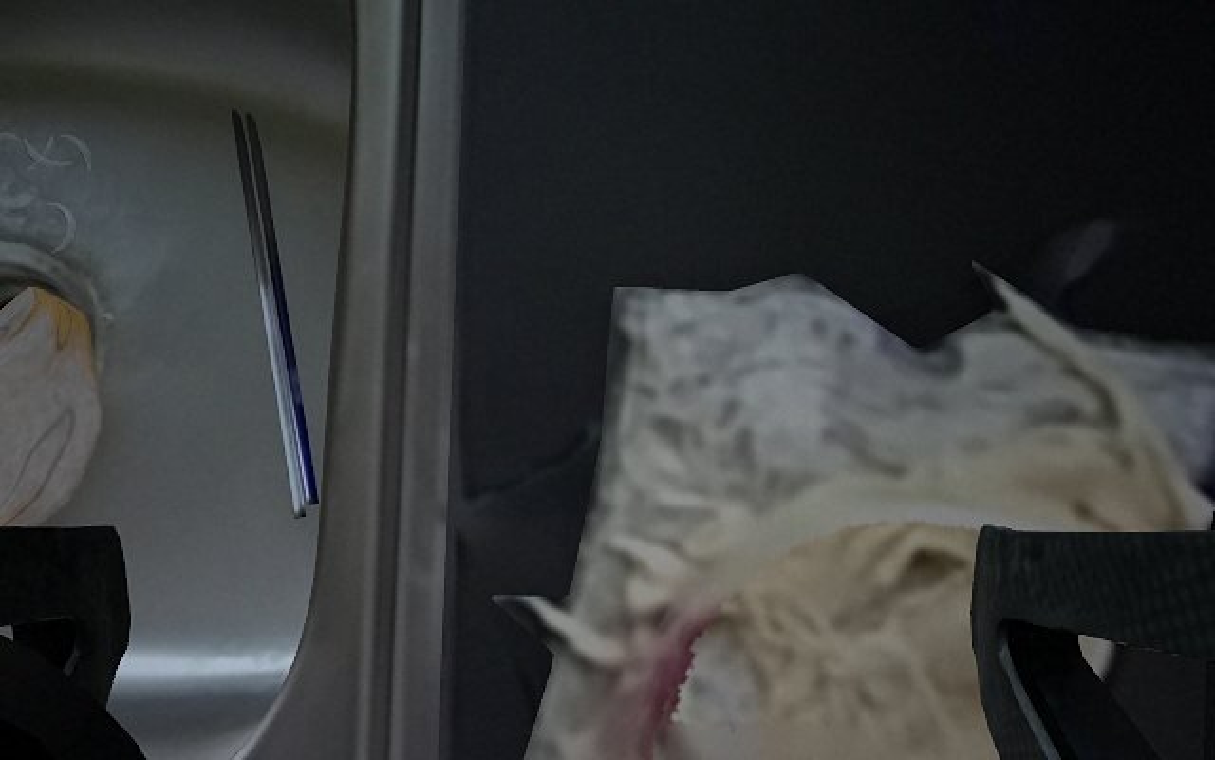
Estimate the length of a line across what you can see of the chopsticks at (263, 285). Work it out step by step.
Real size ~ 21.2 cm
Edges: (236, 110), (300, 516)
Size in pixels = sqrt((300 - 236)**2 + (516 - 110)**2) = 411 px
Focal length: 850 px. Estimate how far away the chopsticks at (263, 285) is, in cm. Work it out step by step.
Distance from the camera = focal length * real size / size in pixels = 850 * 21.2 / 411 = 43.8 cm
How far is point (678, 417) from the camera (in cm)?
21.4
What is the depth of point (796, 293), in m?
0.220
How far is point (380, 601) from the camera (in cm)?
22.0
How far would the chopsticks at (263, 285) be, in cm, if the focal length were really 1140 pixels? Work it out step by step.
Distance from the camera = focal length * real size / size in pixels = 1140 * 21.2 / 411 = 58.8 cm
